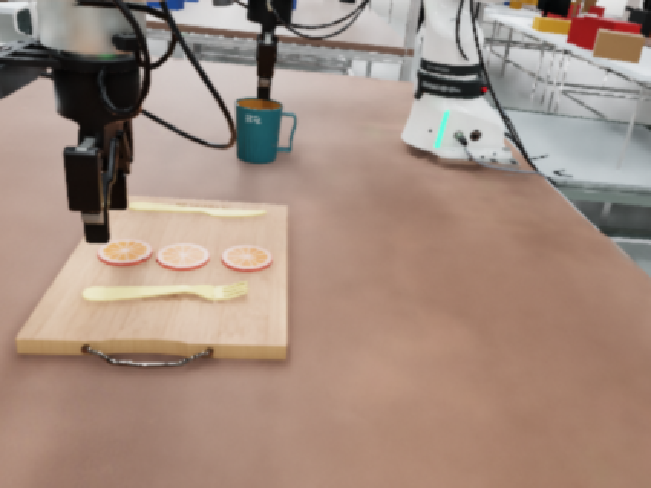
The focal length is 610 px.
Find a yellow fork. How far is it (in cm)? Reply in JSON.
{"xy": [118, 291], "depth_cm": 60.8}
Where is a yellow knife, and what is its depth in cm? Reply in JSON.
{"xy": [245, 214], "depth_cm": 80.9}
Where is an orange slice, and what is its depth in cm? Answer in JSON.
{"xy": [192, 257], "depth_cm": 68.7}
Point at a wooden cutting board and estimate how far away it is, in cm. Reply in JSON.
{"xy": [267, 308], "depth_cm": 62.1}
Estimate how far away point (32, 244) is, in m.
0.716
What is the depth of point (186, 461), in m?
0.455
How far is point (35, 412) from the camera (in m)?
0.481
